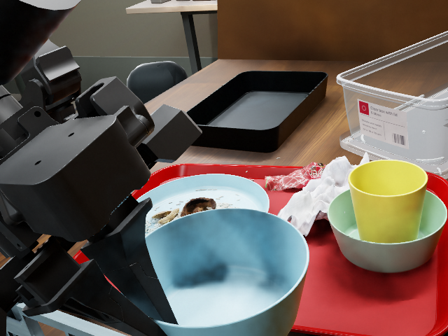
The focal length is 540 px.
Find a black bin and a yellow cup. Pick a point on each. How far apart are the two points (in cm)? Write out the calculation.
Black bin: at (271, 100), depth ≈ 103.7 cm
Yellow cup: at (391, 201), depth ≈ 51.3 cm
Difference across the image ≈ 17.6 cm
Depth difference = 103.7 - 51.3 = 52.4 cm
Straight-line distance = √(difference across the image² + depth difference²) = √(17.6² + 52.4²) = 55.3 cm
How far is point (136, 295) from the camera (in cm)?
30.1
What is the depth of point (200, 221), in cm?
39.0
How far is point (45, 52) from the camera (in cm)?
84.0
